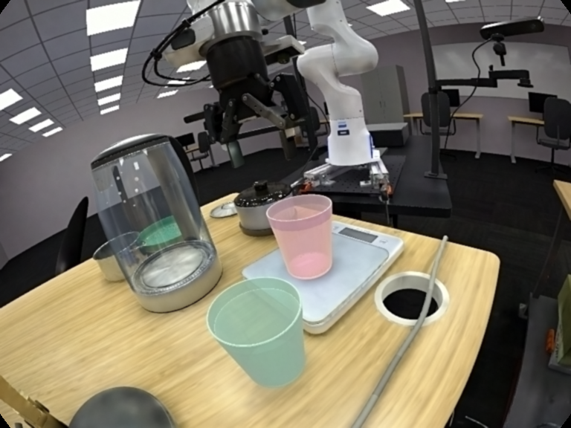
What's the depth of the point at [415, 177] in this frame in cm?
69 cm.
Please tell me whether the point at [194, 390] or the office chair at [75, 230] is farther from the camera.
The office chair at [75, 230].
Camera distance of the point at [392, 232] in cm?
38 cm.
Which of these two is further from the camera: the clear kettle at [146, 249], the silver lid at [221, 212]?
The silver lid.
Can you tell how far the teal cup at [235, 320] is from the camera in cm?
20 cm.
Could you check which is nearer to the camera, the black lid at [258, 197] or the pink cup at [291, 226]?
The pink cup.
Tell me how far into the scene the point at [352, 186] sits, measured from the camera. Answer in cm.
69 cm.
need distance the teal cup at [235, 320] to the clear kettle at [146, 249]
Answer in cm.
15 cm.
